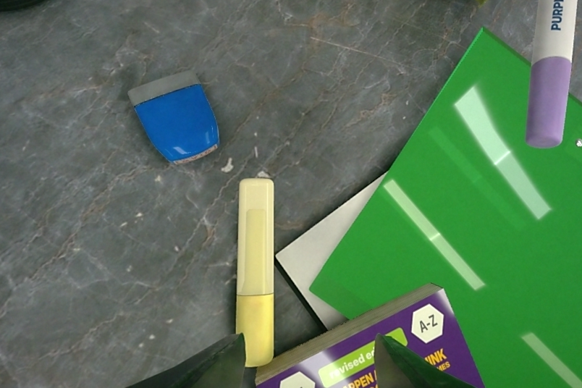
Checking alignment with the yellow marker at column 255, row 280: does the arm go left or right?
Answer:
Left
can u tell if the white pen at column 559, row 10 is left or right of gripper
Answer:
Right
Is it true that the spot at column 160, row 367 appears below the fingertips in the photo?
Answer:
Yes
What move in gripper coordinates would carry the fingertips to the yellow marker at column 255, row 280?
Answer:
Left 3.7 centimetres, down 5.9 centimetres, forward 8.1 centimetres
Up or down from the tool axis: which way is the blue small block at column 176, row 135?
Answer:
Up
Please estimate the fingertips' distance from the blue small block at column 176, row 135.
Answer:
15.1 centimetres
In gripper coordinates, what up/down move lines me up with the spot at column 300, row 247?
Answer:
Down 5.4 centimetres
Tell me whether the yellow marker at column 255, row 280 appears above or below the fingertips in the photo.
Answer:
Above
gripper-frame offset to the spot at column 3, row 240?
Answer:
Left 18.8 centimetres, down 3.1 centimetres, forward 8.5 centimetres
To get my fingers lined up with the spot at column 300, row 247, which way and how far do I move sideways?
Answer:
Left 0.9 centimetres
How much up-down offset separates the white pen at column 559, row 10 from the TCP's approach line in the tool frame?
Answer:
Up 9.4 centimetres
